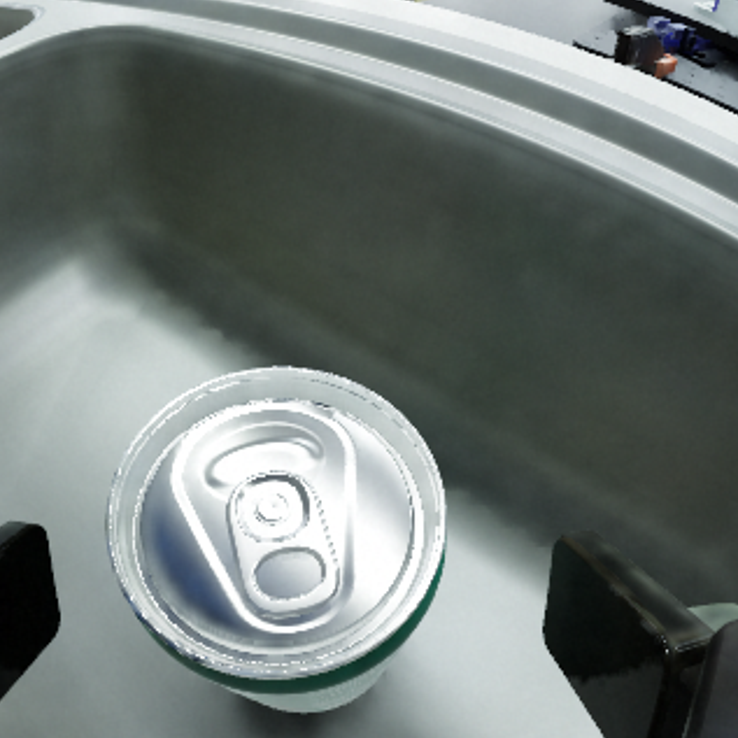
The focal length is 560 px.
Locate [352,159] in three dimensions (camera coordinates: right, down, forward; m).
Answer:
(-0.005, -0.063, 0.160)

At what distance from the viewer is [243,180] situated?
0.196 metres

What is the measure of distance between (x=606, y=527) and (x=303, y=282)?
141mm

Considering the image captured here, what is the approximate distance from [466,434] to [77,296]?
0.189 meters

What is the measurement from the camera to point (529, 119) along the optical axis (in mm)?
131

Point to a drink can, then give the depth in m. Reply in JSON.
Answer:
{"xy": [224, 490], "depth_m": 0.087}

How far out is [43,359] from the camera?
221 mm

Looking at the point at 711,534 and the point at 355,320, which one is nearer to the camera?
the point at 711,534

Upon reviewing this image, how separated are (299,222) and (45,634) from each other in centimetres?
15.4

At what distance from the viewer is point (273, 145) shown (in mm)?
176

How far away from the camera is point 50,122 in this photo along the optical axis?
20.1cm

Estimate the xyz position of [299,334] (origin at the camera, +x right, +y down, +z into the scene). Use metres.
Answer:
(-0.028, -0.014, 0.218)

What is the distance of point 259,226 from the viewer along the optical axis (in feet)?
0.675

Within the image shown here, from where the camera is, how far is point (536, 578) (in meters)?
0.177

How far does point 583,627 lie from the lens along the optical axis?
7.3 cm

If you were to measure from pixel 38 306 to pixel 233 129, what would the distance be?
132 mm

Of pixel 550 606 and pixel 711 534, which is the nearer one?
pixel 550 606

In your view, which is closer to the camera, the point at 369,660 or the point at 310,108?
the point at 369,660
